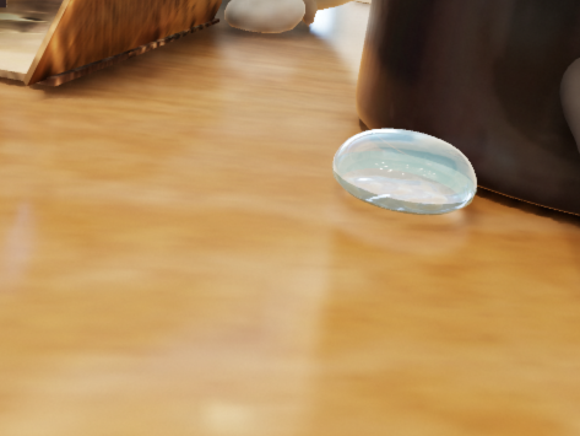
What distance separates point (198, 418) from the camera? Measure in cm. Spell it out.
six centimetres
Camera distance of the glass pebble at pixel (408, 170)? Measure in cm. Spell it out.
nine centimetres
Estimate the real-world distance between point (446, 235) and the glass pebble at pixel (408, 170). Measure in cm. Spell it out.
one centimetre
How far apart, point to point, are point (459, 123) and point (169, 209)? Measure in cm. Spell it out.
four centimetres
For point (169, 209) and point (93, 380), whose distance to the camera is larger?
point (169, 209)
At what distance from the camera does point (72, 209) appear? Measure in cm. Spell it out.
nine centimetres
what is distance of point (459, 123) to the camera
Measure in cm. Spell it out.
eleven centimetres
